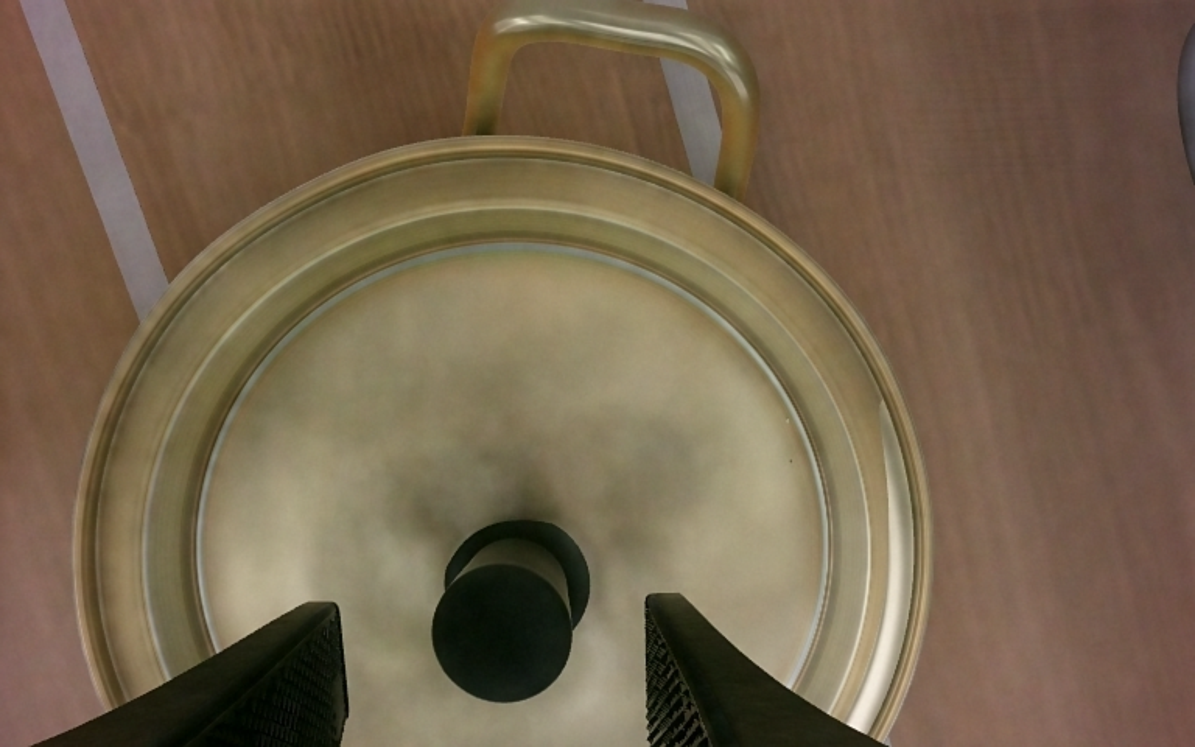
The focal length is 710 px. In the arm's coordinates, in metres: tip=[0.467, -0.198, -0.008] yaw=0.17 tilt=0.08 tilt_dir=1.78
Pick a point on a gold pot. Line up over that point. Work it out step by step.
Gold pot: at (601, 28)
Going straight down, the gripper lands at: (512, 577)
Error right in the picture ~ 0.016 m
Error up in the picture ~ 0.096 m
Picture right, in the arm's axes = (cos(yaw), sin(yaw)) = (cos(0.17), sin(0.17)) = (0.986, 0.169)
Picture up, in the arm's axes = (-sin(yaw), cos(yaw)) = (-0.169, 0.986)
Move = error right * picture right + error up * picture up = 0.016 * (0.986, 0.169) + 0.096 * (-0.169, 0.986) = (0.000, 0.097) m
New position = tip + move = (0.467, -0.198) + (0.000, 0.097) = (0.467, -0.101) m
Distance to move = sqrt(0.000**2 + 0.097**2) = 0.097 m
Lined up before the move (within 0.02 m)? 0.097 >= 0.02, so no
